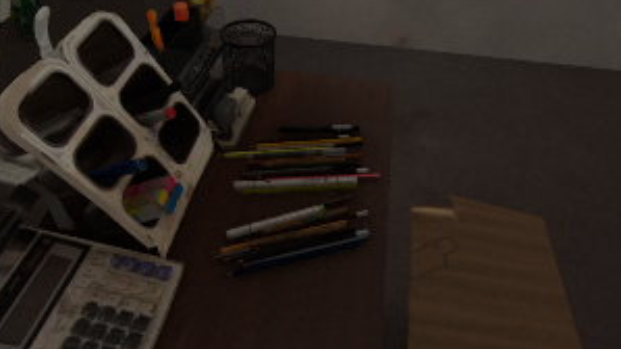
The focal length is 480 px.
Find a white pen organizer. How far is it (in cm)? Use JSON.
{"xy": [69, 73], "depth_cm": 50.4}
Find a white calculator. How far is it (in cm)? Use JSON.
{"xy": [55, 296], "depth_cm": 49.6}
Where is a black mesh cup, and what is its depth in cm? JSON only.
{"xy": [250, 82], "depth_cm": 82.9}
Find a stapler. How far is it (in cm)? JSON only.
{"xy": [225, 119], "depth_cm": 67.8}
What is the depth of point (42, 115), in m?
0.534
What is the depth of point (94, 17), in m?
0.552
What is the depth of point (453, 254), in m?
0.908
